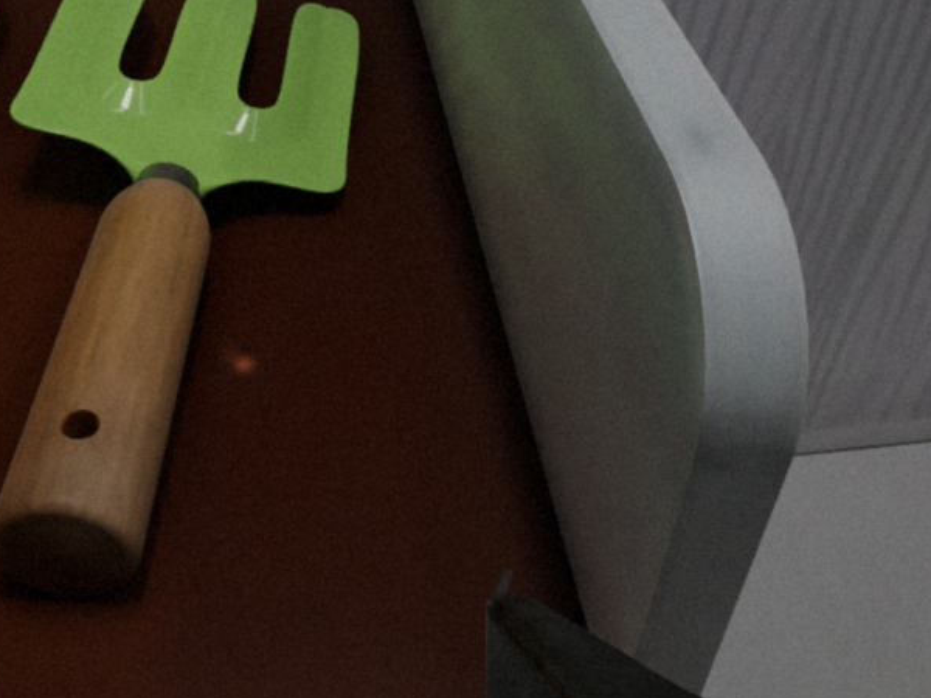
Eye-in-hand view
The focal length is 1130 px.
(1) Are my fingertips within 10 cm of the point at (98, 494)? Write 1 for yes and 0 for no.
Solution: 1
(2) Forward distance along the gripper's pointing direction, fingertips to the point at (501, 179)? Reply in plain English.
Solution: The along-axis distance from the fingertips to the point at (501, 179) works out to 11.4 cm.
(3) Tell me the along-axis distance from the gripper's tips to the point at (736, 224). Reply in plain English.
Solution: The axial distance from the jaws to the point at (736, 224) is 2.3 cm.
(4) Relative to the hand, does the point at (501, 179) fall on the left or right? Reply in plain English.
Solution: In the photo, the point at (501, 179) is found to the right of the gripper.
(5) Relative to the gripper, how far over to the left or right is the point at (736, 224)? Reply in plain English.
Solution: Measured sideways from the fingers, the position of the point at (736, 224) is 5.1 cm right.
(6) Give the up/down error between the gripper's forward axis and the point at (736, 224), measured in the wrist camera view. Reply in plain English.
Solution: The gripper's vertical error to the point at (736, 224), expressed in its own frame, is 3.7 cm up.
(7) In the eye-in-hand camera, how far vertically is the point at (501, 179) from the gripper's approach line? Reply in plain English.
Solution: For the arm to point straight at the point at (501, 179), its up/down shift in the gripper's own frame is 2.5 cm up.
